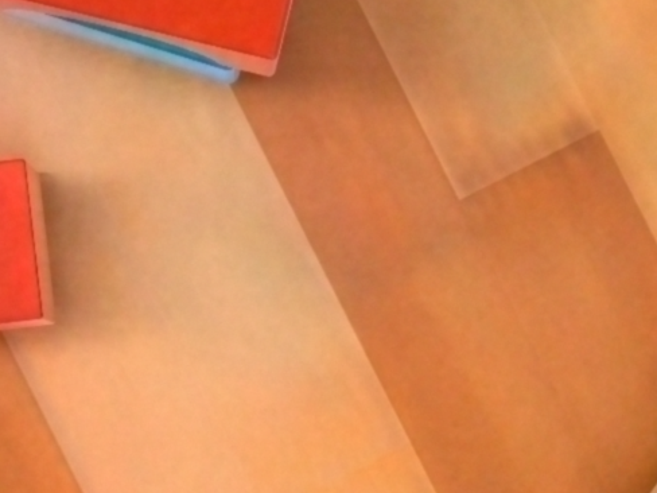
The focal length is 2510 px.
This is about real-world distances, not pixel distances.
The direct distance between the point at 61,22 and the point at 527,124 works out to 9.2 cm.
Seen from the camera, the point at 556,165 lies at a depth of 48.3 cm.
The camera is separated from the point at 527,124 by 48.3 cm.
